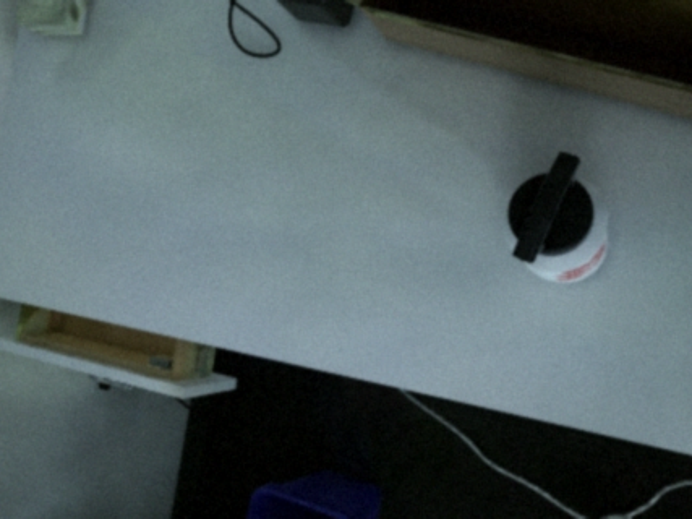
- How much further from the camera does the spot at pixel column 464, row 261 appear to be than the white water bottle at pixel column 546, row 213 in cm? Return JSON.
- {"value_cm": 31}
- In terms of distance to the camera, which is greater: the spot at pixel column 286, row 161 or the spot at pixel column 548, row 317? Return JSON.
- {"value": "spot at pixel column 286, row 161"}
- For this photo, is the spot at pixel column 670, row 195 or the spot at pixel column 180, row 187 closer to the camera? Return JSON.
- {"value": "spot at pixel column 670, row 195"}
